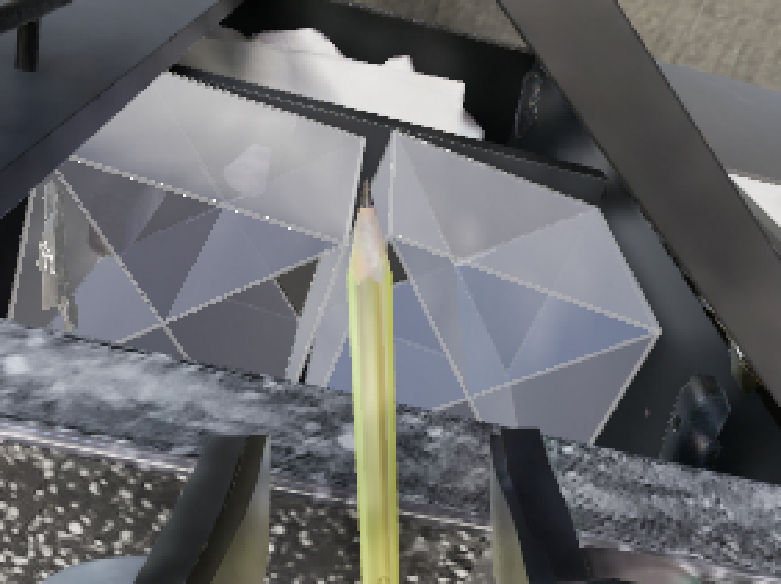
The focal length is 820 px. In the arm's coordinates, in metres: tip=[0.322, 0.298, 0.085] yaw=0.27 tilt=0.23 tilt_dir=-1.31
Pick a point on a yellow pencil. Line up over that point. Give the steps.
Yellow pencil: pixel (375, 505)
Going straight down, the gripper lands at: (386, 364)
Gap right in the picture ~ -0.003 m
Gap up in the picture ~ -0.032 m
Picture right, in the arm's axes = (cos(yaw), sin(yaw)) = (cos(0.27), sin(0.27)) = (0.964, 0.267)
Picture up, in the arm's axes = (-sin(yaw), cos(yaw)) = (-0.267, 0.964)
Move = gap right * picture right + gap up * picture up = -0.003 * (0.964, 0.267) + (-0.032) * (-0.267, 0.964) = (0.006, -0.032) m
New position = tip + move = (0.322, 0.298) + (0.006, -0.032) = (0.328, 0.266) m
Length of the move = sqrt(0.006**2 + (-0.032)**2) = 0.033 m
Already lined up (within 0.02 m)? 0.033 >= 0.02, so no
